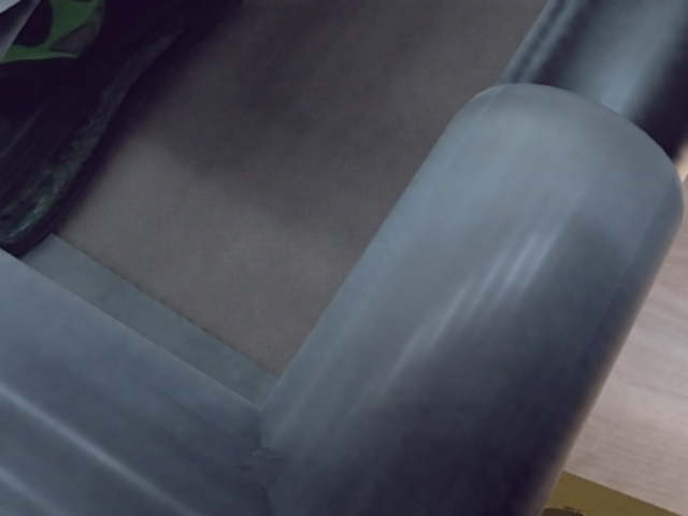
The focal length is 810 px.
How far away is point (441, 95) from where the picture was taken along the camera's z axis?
0.834ft

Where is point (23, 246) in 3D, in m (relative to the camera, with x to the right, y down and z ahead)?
(-0.091, -0.003, 0.230)

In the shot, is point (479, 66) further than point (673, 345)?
Yes

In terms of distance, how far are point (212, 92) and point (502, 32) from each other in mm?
95

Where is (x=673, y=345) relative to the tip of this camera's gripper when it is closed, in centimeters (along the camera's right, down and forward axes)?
(9.2, 0.1, 13.1)

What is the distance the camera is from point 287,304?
9.03 inches

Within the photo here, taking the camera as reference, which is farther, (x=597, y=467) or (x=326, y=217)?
(x=326, y=217)

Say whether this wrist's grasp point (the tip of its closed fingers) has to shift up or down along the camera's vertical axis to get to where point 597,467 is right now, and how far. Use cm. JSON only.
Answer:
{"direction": "down", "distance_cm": 3.2}

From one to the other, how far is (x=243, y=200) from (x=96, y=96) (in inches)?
2.01

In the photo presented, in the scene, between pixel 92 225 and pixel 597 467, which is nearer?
pixel 597 467

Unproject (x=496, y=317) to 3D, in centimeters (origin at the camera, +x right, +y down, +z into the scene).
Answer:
(0.5, 0.2, 2.9)

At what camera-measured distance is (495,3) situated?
26.6 centimetres

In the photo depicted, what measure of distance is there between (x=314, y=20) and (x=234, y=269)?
0.295 ft

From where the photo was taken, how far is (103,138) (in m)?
0.240

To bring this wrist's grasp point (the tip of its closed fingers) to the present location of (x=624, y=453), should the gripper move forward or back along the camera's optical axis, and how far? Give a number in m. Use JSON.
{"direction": "forward", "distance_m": 0.120}

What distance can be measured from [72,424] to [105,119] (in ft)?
0.732

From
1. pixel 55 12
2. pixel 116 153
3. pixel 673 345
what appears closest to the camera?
pixel 55 12

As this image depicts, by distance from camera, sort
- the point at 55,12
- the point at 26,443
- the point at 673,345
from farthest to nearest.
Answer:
1. the point at 673,345
2. the point at 55,12
3. the point at 26,443

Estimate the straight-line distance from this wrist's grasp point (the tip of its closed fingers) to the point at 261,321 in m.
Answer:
0.133

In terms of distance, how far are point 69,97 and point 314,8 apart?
8.8cm

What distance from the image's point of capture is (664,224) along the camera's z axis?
0.033m

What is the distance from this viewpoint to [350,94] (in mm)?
255

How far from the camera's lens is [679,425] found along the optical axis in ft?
0.720

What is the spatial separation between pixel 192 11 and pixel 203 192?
0.187 feet

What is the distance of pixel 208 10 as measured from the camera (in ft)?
0.838

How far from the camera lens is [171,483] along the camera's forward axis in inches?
1.06

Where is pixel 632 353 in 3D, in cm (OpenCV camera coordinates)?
(8.1, 2.7, 22.7)
